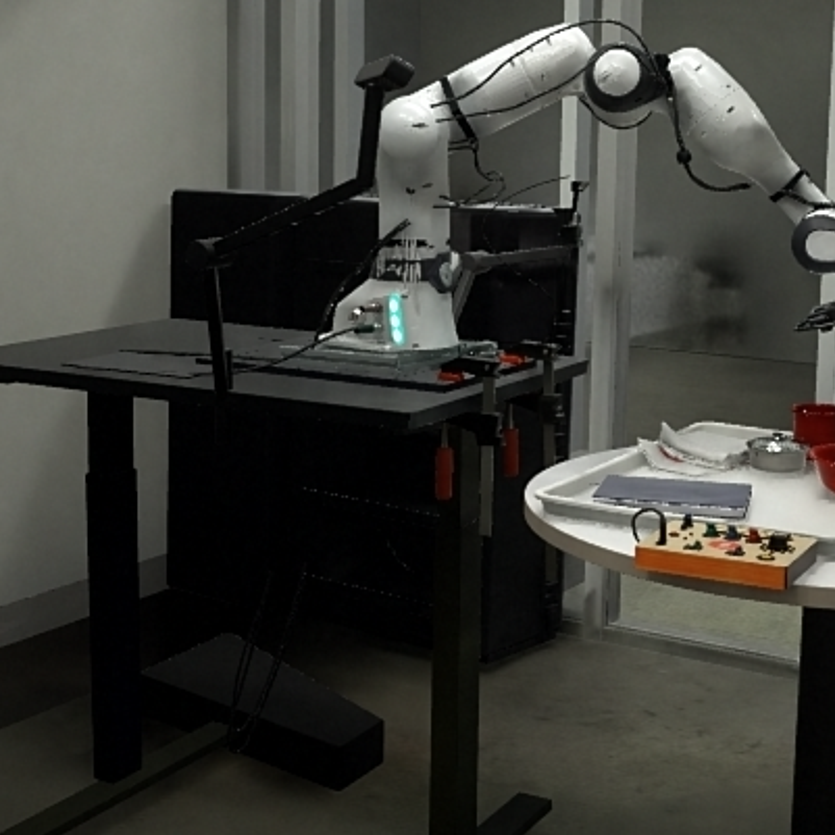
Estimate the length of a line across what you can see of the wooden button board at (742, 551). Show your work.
Real span ~ 21.0 cm
Endpoints: (645, 538), (813, 562)
Span in pixels = sqrt((813 - 645)**2 + (562 - 538)**2) = 170 px
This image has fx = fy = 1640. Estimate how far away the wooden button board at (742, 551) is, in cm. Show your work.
Depth = focal length * real span / span in pixels = 1640 * 21.0 / 170 = 202.6 cm
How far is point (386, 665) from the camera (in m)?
3.84
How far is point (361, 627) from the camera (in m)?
4.05
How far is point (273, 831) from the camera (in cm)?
294.8
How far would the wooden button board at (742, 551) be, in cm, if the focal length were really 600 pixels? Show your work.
Depth = focal length * real span / span in pixels = 600 * 21.0 / 170 = 74.1 cm
